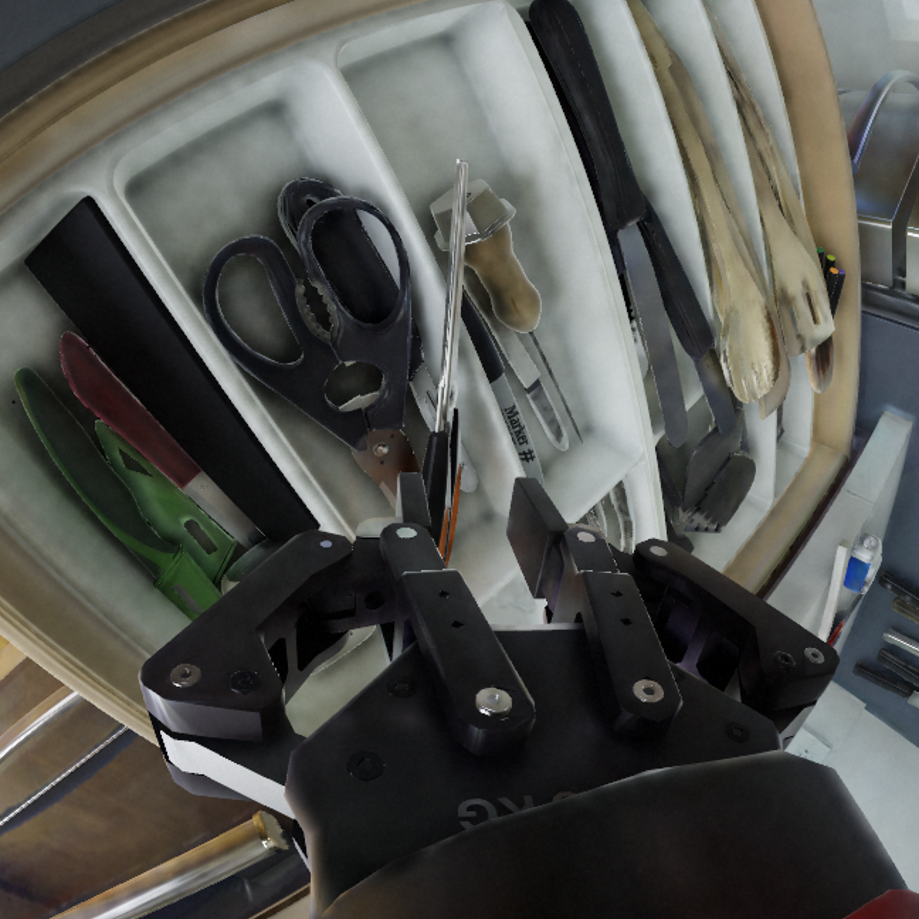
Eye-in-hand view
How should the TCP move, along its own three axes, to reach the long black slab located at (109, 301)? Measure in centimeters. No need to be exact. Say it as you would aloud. Twelve centimetres to the left, then seven centimetres up, then three centimetres forward
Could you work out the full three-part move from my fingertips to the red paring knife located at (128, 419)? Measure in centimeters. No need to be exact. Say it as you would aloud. Thirteen centimetres to the left, then two centimetres up, then five centimetres forward
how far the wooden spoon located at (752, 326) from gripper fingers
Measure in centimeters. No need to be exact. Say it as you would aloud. Thirty centimetres
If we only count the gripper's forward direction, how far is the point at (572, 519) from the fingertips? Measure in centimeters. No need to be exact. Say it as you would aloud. Twelve centimetres
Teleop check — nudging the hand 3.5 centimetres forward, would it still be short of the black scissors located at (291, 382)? Yep
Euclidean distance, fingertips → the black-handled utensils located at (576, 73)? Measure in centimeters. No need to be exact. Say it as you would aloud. Twenty-three centimetres
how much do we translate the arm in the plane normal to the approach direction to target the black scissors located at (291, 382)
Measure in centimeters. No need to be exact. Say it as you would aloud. Six centimetres to the left, then two centimetres up
